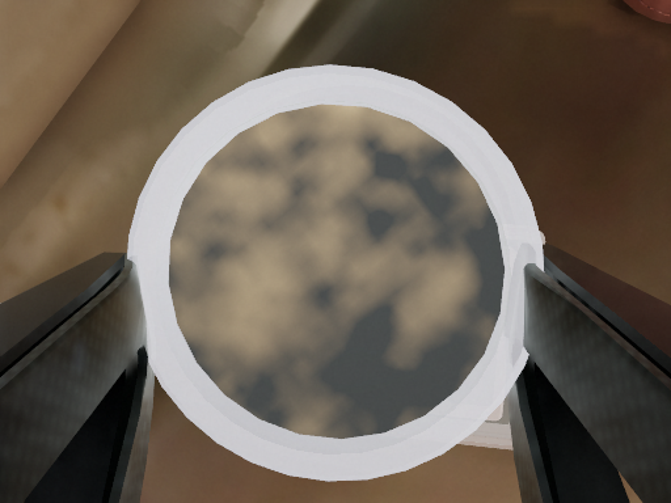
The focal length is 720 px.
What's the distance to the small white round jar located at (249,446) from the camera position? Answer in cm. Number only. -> 7.9
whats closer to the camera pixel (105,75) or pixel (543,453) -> pixel (543,453)
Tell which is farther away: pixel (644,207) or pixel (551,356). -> pixel (644,207)
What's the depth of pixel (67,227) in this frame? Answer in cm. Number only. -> 21.3
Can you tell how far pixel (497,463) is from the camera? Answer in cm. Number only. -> 20.4
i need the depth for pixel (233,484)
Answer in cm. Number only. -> 21.6
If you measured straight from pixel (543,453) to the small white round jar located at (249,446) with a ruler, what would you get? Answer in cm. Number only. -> 3.1
